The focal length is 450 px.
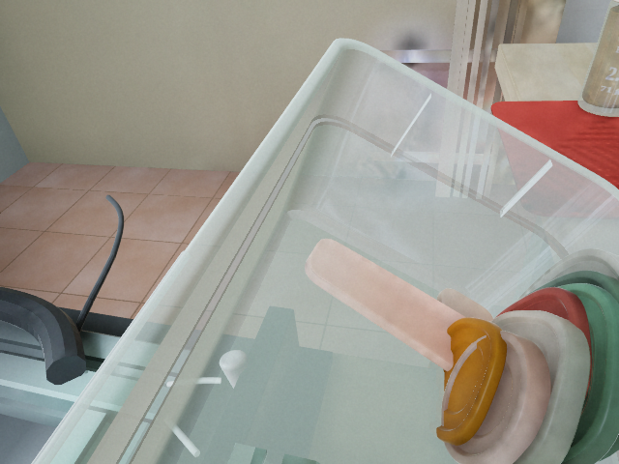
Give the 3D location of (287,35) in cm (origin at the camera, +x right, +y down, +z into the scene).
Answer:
(-8.4, -76.2, 173.1)

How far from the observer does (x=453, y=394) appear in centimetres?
24.2

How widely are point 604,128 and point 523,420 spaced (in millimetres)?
296

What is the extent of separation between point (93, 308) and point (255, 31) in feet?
3.91

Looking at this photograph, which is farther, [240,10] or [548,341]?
[240,10]

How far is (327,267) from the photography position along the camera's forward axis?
0.879 ft

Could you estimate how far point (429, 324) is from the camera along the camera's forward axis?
270 mm

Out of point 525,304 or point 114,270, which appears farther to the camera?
point 114,270

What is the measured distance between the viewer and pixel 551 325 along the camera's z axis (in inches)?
8.10

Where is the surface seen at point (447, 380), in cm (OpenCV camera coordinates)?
(7.8, 8.4, 25.4)

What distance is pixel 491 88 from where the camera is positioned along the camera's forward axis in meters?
1.69

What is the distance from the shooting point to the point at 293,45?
1.75 m

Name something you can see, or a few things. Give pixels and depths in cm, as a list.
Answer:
- light grey kitchenware (564, 410): 18.2 cm
- small mustard-orange slab (460, 417): 22.3 cm
- pale pink slab (412, 322): 26.6 cm
- pale pink disc (504, 439): 18.8 cm

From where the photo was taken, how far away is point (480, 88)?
5.176ft

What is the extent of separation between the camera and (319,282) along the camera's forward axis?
26.1 centimetres

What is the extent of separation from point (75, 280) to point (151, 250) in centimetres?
28.3

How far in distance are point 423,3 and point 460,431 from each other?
165.3 centimetres

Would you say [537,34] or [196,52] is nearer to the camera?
[537,34]
